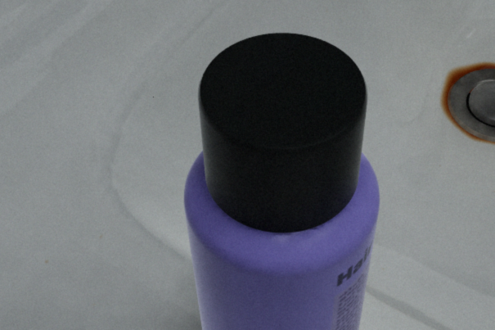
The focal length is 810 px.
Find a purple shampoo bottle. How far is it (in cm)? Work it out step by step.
Location: (252, 311)
Edge pixels: (197, 297), (363, 299)
Apparent size = √((363 - 197)² + (299 - 297)²) = 166 px
Real size ≈ 3.7 cm
Distance from the camera = focal length · real size / apparent size = 810 · 3.7 / 166 = 18.1 cm
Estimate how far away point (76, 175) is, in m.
0.29
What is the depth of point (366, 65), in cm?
45.0
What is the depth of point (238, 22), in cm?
36.9
